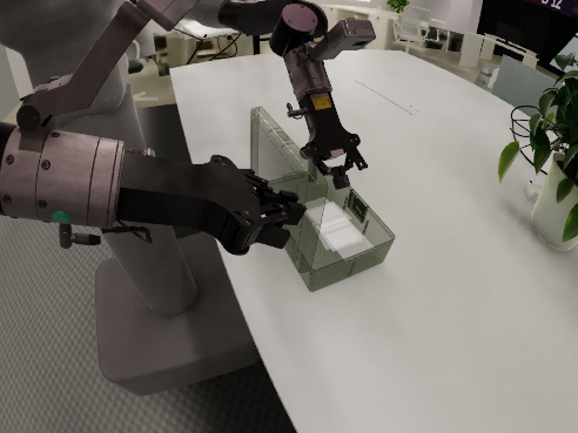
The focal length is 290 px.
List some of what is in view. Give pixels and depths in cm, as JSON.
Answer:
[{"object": "clear rectangular sheet", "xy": [335, 238], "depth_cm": 37.5}]

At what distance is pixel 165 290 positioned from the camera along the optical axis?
710 mm

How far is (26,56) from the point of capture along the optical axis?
0.257 m

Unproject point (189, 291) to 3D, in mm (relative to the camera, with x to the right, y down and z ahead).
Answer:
(-289, 220, 805)

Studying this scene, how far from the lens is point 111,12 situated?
0.951ft

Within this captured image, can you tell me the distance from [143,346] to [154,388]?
0.174 metres

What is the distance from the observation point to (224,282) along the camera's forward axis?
2.957 feet

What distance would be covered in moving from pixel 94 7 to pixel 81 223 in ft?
1.034

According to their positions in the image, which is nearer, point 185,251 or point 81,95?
point 81,95

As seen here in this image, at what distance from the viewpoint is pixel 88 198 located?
0.136m

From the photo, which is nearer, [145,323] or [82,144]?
[82,144]

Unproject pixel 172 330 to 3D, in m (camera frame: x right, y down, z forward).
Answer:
(-0.343, 0.334, 0.771)

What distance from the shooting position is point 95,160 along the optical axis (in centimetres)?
13.6

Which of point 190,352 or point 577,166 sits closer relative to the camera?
point 577,166

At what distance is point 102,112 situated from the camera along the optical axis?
37.9cm

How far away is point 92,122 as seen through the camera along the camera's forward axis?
0.380m

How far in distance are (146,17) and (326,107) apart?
1.092 feet

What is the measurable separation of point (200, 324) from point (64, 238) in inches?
27.55
